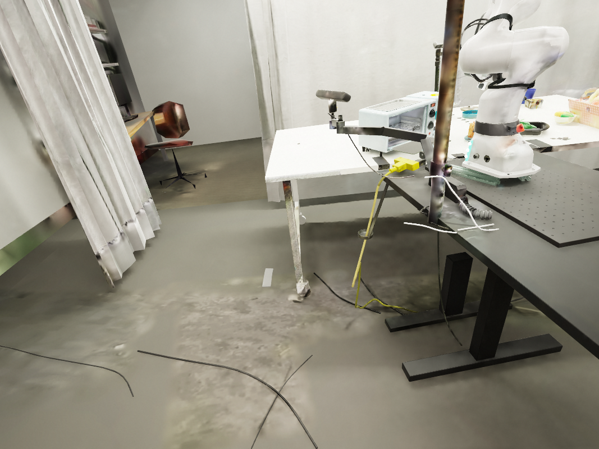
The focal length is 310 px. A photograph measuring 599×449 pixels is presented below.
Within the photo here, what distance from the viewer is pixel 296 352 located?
4.963ft

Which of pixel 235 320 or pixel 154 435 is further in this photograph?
pixel 235 320

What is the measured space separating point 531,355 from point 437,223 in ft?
2.96

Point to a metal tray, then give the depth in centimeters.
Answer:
(403, 103), 155.4 centimeters

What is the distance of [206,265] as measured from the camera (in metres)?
2.19

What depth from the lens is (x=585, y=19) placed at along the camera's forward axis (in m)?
2.21

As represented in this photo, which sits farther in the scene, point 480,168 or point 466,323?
point 466,323

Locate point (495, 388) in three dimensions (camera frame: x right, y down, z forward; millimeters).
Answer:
(768, 647, 1302)

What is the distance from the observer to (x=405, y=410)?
124.8 centimetres

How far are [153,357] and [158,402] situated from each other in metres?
0.26

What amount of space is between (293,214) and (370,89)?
1.37m

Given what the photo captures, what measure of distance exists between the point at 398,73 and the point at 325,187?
100.5cm

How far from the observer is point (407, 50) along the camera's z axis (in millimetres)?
2258

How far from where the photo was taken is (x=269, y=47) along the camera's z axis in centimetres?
222.4

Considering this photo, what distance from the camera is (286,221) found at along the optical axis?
2.64m

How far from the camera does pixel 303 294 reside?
1819 mm

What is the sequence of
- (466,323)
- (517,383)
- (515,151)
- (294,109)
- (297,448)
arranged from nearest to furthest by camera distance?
(515,151) < (297,448) < (517,383) < (466,323) < (294,109)

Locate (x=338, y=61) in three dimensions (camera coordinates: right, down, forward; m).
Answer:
(0.273, -1.174, 2.279)
